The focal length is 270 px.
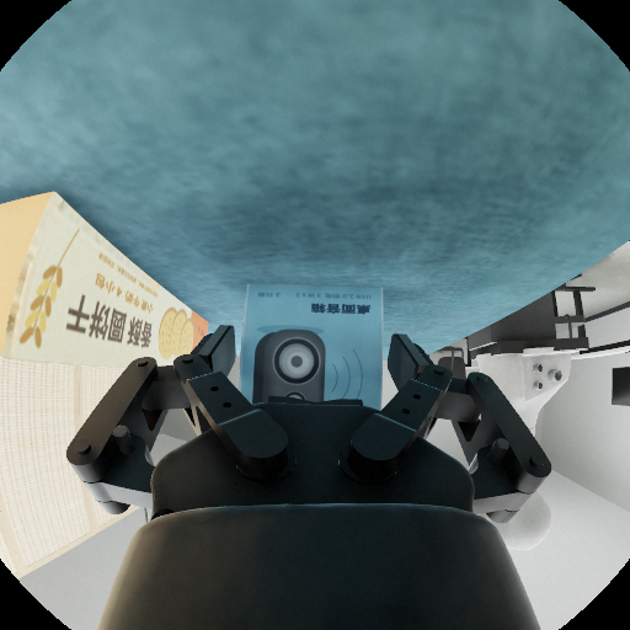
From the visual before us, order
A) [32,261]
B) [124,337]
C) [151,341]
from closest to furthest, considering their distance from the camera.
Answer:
[32,261] → [124,337] → [151,341]

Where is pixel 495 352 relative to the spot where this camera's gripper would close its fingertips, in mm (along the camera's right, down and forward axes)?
(303, 48, 236)

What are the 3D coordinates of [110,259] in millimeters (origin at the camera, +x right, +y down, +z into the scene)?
(-82, -22, 87)

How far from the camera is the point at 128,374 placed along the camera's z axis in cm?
8.4

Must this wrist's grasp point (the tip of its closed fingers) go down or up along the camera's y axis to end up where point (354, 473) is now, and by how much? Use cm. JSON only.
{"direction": "down", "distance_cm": 2.2}

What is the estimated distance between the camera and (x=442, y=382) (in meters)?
0.095

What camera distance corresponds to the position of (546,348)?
1.113 ft

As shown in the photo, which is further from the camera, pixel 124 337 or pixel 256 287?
pixel 256 287

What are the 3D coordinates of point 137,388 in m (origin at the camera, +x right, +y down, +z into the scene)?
(-0.061, 0.025, 0.078)

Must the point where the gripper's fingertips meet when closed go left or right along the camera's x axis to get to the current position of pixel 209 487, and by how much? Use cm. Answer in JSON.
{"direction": "left", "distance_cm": 2.2}

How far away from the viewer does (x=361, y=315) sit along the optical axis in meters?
0.134

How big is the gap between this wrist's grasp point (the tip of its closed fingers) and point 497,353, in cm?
37.8

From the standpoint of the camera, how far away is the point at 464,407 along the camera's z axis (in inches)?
3.81

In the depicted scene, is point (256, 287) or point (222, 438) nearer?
point (222, 438)

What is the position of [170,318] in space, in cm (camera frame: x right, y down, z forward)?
(-9.4, 0.2, 16.2)

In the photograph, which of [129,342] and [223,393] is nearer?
[223,393]

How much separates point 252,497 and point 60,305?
3.17 inches

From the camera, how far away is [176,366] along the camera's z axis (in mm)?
94

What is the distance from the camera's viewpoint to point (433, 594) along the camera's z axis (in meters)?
0.014

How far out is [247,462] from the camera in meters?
0.052

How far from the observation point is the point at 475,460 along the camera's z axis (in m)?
0.067

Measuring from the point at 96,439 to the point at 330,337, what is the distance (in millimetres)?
107

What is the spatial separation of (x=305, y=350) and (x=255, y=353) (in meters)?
0.025

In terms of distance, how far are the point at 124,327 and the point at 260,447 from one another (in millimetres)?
94

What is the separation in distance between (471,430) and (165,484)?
110 mm

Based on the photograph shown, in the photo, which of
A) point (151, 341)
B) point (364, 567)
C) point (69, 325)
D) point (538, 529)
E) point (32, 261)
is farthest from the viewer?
point (538, 529)

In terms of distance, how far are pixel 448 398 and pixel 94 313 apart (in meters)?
0.143
